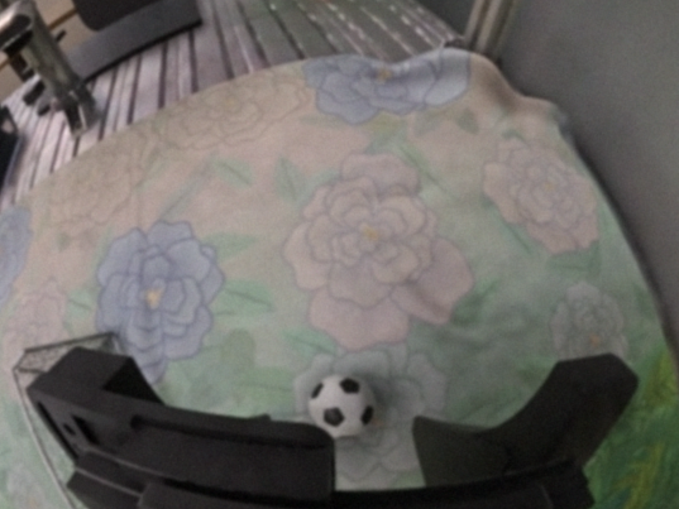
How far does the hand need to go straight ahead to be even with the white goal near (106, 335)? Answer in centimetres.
3.5 cm
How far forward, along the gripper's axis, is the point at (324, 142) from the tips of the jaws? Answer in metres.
0.147 m
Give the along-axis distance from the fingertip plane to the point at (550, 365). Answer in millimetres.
34 mm
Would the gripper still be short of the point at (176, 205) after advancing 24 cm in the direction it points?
no
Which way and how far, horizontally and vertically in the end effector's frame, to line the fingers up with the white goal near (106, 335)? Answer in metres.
0.166 m to the left, 0.022 m up
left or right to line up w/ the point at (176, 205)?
left
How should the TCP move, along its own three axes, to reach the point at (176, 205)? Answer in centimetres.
12.9 cm to the left, 9.6 cm up, 10.9 cm forward
